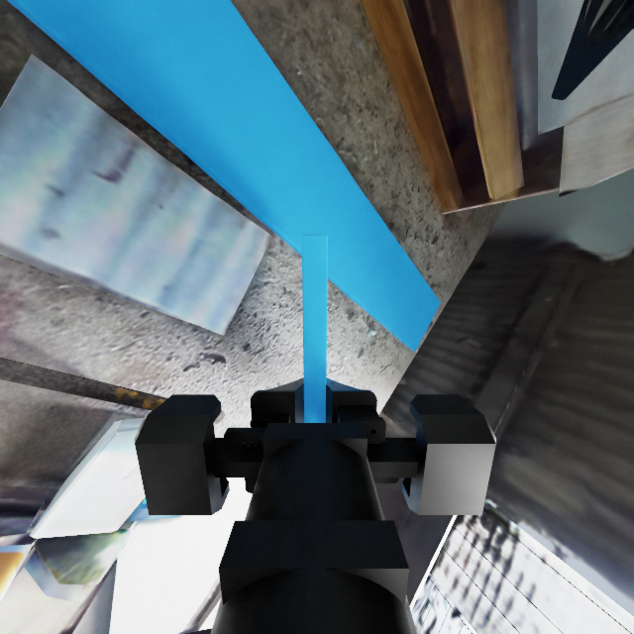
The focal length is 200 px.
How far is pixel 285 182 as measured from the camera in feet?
1.040

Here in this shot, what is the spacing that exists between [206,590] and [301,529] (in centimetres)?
64.1

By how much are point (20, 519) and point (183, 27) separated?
0.581 m

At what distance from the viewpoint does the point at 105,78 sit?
204mm

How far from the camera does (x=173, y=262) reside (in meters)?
0.271

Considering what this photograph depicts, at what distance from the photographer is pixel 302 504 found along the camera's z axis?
0.208 ft

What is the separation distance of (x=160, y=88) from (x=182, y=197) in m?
0.110

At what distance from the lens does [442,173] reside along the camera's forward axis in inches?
19.47

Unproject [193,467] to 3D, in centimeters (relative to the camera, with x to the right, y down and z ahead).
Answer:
(-6.1, 7.5, 9.7)

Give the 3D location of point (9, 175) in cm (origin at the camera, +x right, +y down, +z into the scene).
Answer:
(-29.8, -13.7, 18.9)

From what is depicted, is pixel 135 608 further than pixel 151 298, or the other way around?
pixel 135 608

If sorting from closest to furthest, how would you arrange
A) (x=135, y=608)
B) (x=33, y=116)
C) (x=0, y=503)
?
1. (x=33, y=116)
2. (x=0, y=503)
3. (x=135, y=608)

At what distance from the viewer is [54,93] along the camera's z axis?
0.194 meters

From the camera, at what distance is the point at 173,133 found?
238 mm

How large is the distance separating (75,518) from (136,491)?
0.169 ft

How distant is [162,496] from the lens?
0.330 feet

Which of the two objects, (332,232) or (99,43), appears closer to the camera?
(99,43)
